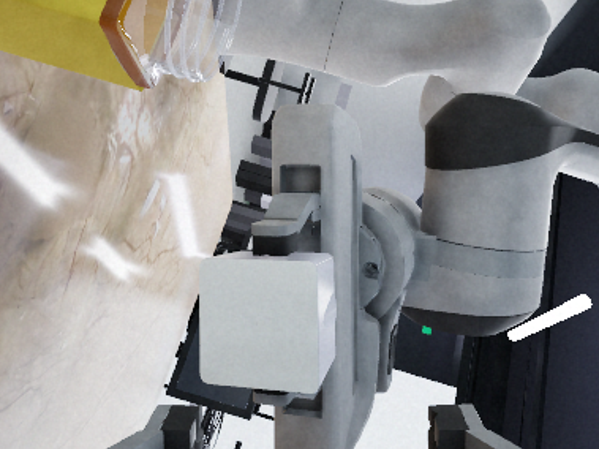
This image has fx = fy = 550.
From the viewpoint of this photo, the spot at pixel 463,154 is 38.5 cm away.
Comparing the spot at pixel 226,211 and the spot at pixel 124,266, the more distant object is the spot at pixel 226,211.
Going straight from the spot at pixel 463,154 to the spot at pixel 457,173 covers 1.5 cm.
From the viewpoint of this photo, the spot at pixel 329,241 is 29.5 cm away.
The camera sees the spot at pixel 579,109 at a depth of 62.9 cm.
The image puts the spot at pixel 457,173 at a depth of 39.2 cm.
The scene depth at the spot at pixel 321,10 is 63.8 cm.
